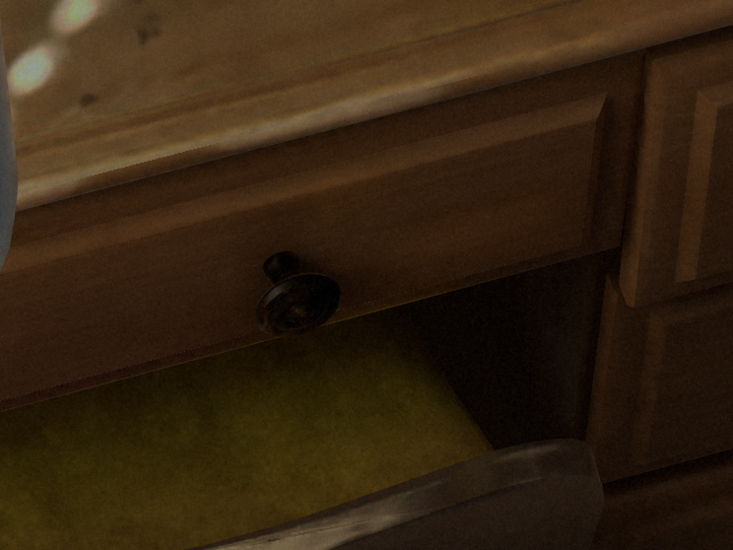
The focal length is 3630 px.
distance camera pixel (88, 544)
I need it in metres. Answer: 1.36m
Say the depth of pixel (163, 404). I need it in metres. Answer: 1.37m
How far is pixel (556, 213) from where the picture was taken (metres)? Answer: 1.24m
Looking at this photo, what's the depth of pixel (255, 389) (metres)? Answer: 1.37m
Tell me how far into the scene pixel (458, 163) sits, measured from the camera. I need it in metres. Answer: 1.20m
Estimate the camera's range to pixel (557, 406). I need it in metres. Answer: 1.43m
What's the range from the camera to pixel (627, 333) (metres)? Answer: 1.34m
